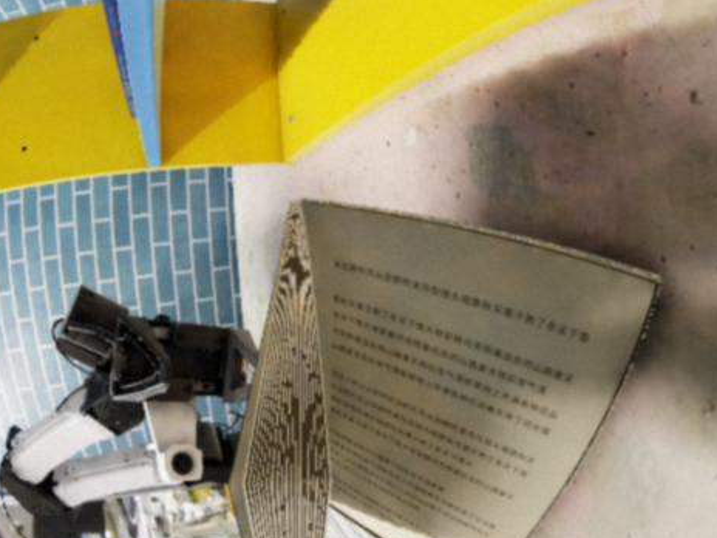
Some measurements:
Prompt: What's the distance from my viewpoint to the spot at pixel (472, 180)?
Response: 0.162 meters.

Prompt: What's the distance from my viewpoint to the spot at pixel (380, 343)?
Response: 0.146 meters.

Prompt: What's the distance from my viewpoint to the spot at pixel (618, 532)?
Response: 0.090 meters.

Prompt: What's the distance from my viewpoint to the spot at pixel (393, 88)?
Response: 0.192 meters.

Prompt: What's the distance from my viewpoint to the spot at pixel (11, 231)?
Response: 0.513 meters.

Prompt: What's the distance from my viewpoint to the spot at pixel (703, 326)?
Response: 0.076 meters.

